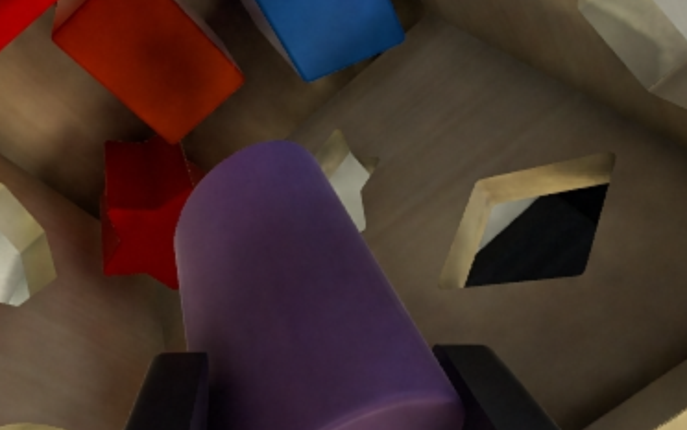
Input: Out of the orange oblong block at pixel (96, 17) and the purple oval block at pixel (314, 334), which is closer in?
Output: the purple oval block
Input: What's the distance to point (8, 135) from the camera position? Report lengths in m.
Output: around 0.14 metres
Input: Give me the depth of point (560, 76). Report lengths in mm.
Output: around 128 millimetres
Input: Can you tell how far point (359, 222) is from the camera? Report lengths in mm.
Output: around 224 millimetres
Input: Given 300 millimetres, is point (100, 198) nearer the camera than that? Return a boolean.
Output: true
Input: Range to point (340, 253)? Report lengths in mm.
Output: around 71 millimetres
